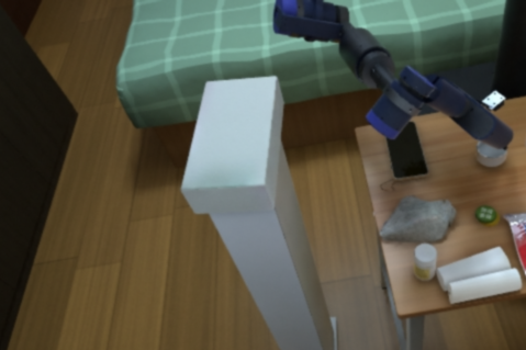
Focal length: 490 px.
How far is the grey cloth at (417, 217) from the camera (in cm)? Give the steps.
Actual size ≈ 9.0 cm
Edges: (414, 242), (421, 199)
Size in the image = √((421 - 414)² + (242 - 199)²) = 44 px
Depth = focal length · actual size / size in the image = 490 · 9.0 / 44 = 100.2 cm
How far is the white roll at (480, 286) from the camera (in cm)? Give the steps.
Actual size ≈ 12.3 cm
Edges: (449, 293), (520, 278)
Size in the image = √((520 - 449)² + (293 - 278)²) = 73 px
Depth = focal length · actual size / size in the image = 490 · 12.3 / 73 = 82.6 cm
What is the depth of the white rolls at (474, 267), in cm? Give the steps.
Actual size ≈ 12.8 cm
Edges: (438, 280), (507, 256)
Size in the image = √((507 - 438)² + (280 - 256)²) = 73 px
Depth = focal length · actual size / size in the image = 490 · 12.8 / 73 = 85.9 cm
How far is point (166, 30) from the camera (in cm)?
193.5
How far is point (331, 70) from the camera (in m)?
1.811
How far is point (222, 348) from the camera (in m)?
1.642
